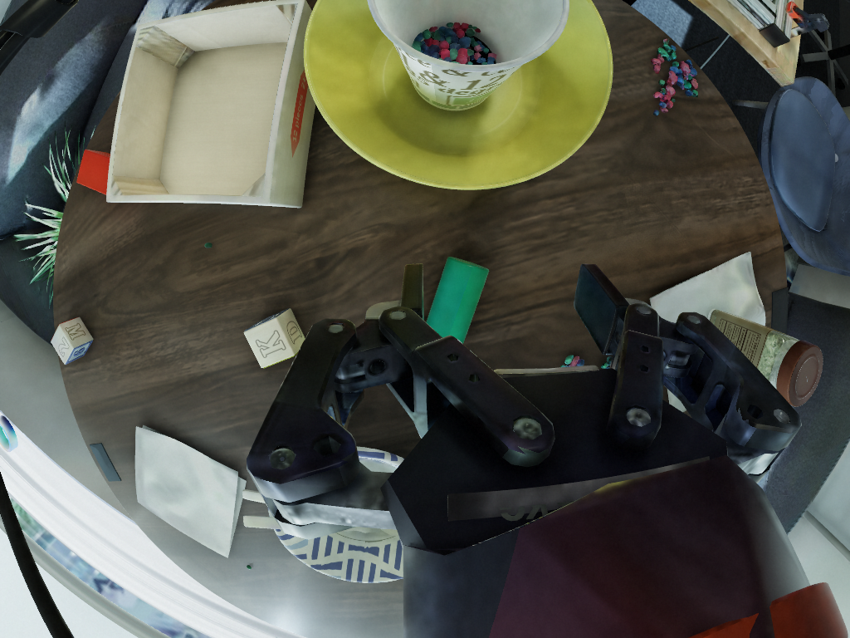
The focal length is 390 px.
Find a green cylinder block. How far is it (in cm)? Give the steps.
Position in the image: (444, 317)
Opposite edges: (435, 292), (476, 306)
Size in the image = sqrt((476 - 435)**2 + (306 - 292)**2) = 43 px
Physical size ~ 2.8 cm
Distance = focal length * physical size / size in the image = 390 * 2.8 / 43 = 25.4 cm
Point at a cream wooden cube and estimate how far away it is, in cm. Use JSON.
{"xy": [286, 332], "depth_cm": 25.6}
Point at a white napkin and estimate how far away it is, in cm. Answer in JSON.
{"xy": [214, 488], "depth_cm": 31.0}
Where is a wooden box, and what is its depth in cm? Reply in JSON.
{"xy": [218, 131], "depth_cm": 24.2}
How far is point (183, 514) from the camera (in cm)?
31.7
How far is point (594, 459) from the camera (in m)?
0.073
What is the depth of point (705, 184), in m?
0.251
